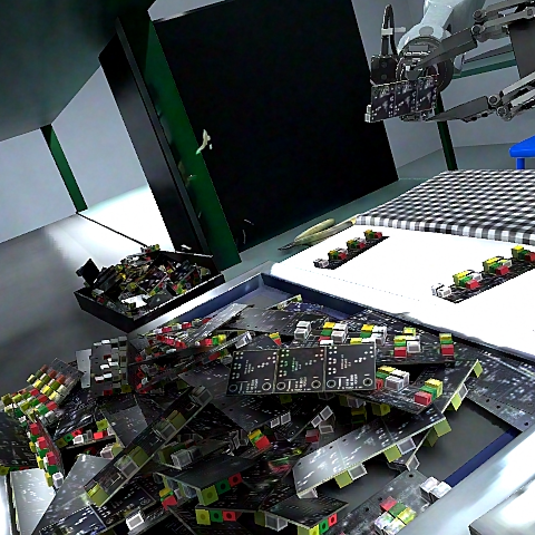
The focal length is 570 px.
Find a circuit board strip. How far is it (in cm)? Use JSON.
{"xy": [394, 99], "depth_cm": 64.5}
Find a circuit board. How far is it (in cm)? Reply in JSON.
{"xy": [245, 373], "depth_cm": 41.6}
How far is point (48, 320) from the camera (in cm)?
101.3
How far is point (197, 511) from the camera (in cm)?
33.0
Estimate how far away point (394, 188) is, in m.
1.042
